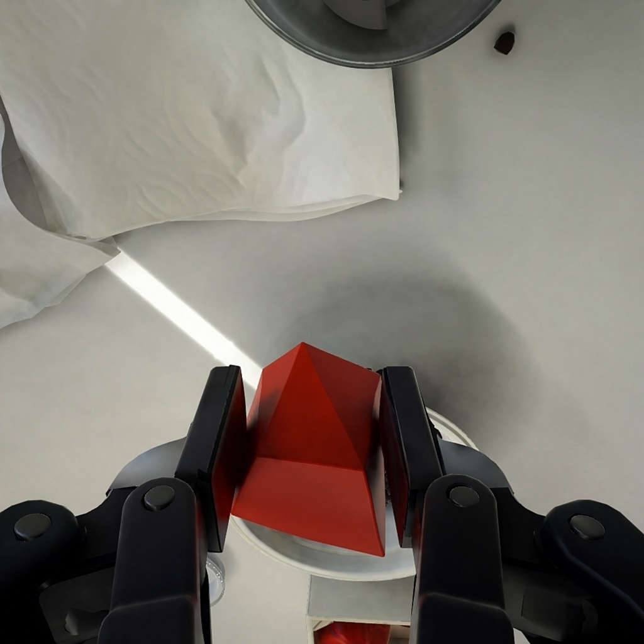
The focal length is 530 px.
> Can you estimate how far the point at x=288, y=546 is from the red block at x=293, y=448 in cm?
Around 25.3cm
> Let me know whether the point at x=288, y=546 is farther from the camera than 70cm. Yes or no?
No
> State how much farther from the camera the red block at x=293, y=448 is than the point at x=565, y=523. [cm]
Around 3.1cm
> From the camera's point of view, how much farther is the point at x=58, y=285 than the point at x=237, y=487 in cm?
Around 17.4cm
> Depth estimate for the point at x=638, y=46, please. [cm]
Around 22.9cm
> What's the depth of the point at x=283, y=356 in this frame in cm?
Around 14.5cm
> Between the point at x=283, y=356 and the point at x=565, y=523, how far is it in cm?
Around 8.2cm
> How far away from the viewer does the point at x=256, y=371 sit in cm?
Around 33.1cm
